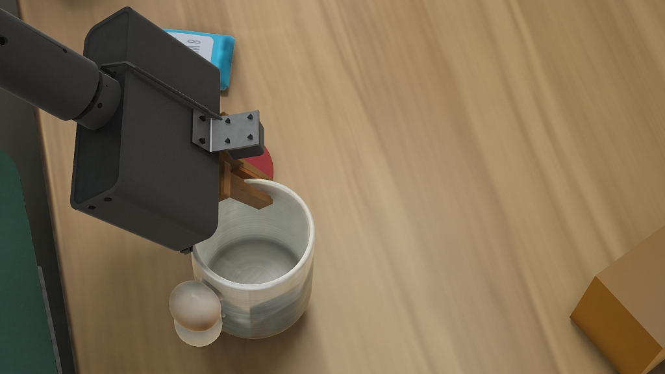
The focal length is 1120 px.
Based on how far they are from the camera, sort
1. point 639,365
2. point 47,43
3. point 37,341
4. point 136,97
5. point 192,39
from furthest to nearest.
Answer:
point 37,341
point 192,39
point 639,365
point 136,97
point 47,43

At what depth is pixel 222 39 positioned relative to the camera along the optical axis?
3.288 ft

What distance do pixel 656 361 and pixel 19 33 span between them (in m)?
0.536

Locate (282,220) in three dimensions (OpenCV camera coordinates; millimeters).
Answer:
(-38, 26, 856)

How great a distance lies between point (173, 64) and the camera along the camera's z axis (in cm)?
76.0

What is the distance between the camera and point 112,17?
757 mm

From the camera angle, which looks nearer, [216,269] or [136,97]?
[136,97]

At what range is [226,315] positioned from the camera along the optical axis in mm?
822

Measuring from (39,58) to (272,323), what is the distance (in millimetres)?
276

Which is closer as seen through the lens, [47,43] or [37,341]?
[47,43]

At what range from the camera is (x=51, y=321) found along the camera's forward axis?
4.934 ft

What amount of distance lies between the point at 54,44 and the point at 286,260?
0.285 meters

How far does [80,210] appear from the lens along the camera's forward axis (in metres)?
0.699

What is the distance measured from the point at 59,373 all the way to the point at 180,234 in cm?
80.7

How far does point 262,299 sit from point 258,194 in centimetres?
7.8

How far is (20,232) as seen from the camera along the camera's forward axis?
1469mm

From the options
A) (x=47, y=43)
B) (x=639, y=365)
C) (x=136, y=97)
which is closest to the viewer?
(x=47, y=43)

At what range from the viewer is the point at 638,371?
2.830ft

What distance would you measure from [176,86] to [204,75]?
3.6 cm

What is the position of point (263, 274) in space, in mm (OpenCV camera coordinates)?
(-54, 69, 878)

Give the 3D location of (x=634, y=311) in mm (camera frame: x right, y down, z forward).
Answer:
(224, 92, 830)

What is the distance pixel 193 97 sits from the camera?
2.513 feet
